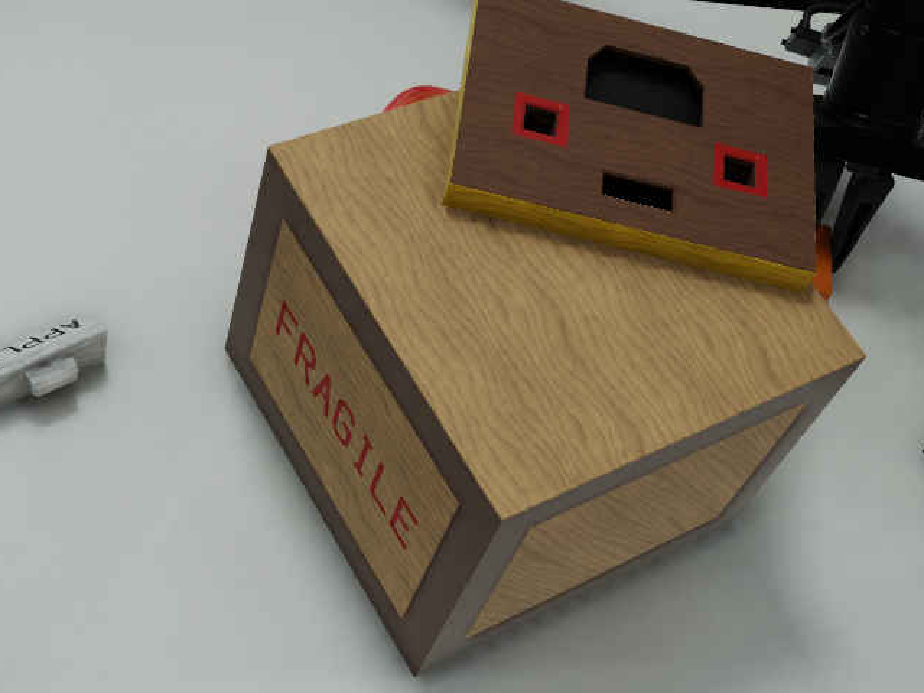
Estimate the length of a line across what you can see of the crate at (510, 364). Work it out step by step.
True size ≈ 25.5 cm
Edges: (404, 107), (662, 555)
Size in the image = √((662 - 404)² + (555 - 107)²) = 517 px
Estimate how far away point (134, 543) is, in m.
0.771
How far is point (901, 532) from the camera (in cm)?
88.7
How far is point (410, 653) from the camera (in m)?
0.761
